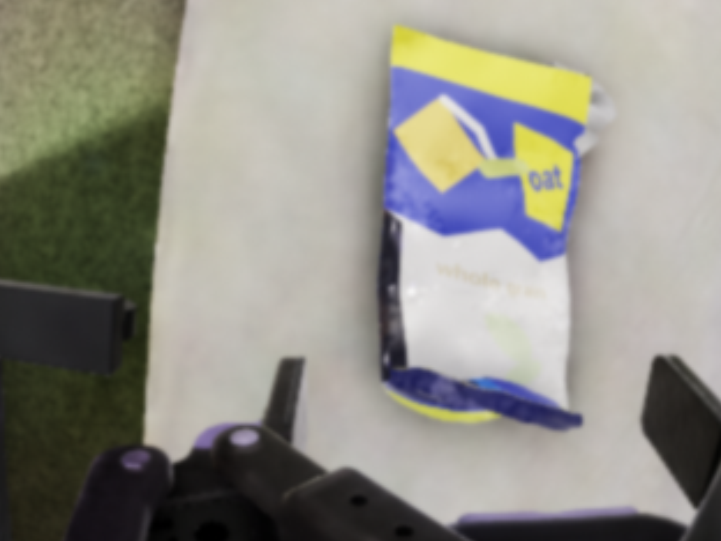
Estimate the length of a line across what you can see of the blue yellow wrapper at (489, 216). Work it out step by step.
Actual span ≈ 10.8 cm
Endpoints: (469, 422), (506, 57)
Apparent span = √((506 - 469)² + (422 - 57)²) = 367 px
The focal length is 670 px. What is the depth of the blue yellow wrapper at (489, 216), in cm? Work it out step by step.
Depth = focal length · actual span / apparent span = 670 · 10.8 / 367 = 19.7 cm
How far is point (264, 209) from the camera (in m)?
0.199
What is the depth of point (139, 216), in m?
0.638
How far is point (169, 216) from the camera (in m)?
0.200
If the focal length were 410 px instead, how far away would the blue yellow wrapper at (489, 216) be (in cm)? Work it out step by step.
Depth = focal length · actual span / apparent span = 410 · 10.8 / 367 = 12.1 cm
